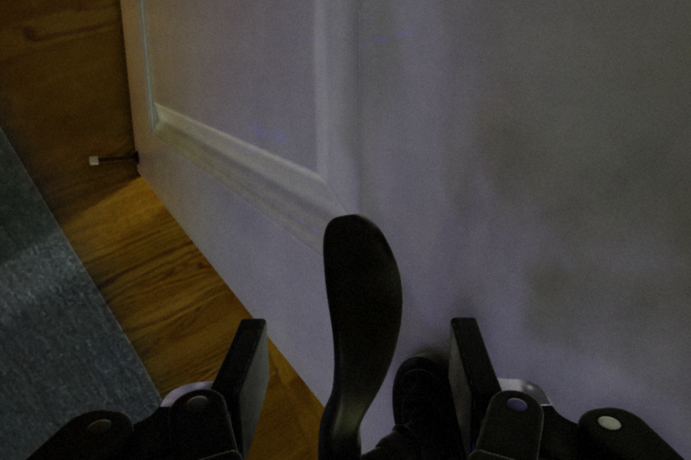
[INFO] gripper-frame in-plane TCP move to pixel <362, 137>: right: 0.0 cm, up: 5.1 cm
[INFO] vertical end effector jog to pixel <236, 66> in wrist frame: up: 8.1 cm
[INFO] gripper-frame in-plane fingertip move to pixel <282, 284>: left: 5.6 cm, down: 6.5 cm
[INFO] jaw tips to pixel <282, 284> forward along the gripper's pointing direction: 18.3 cm
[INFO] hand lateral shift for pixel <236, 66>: left: 9.6 cm
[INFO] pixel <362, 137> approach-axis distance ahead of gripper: 9.1 cm
